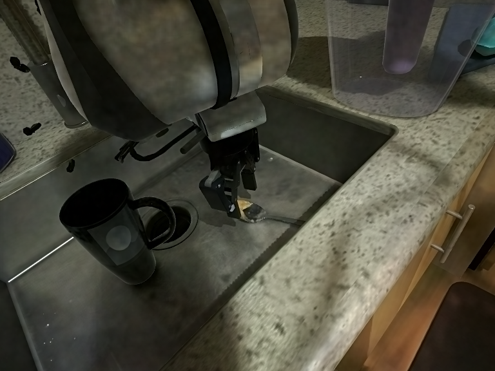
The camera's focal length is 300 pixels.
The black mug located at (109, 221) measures 13.8 centimetres across.
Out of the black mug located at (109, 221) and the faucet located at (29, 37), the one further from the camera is the faucet.
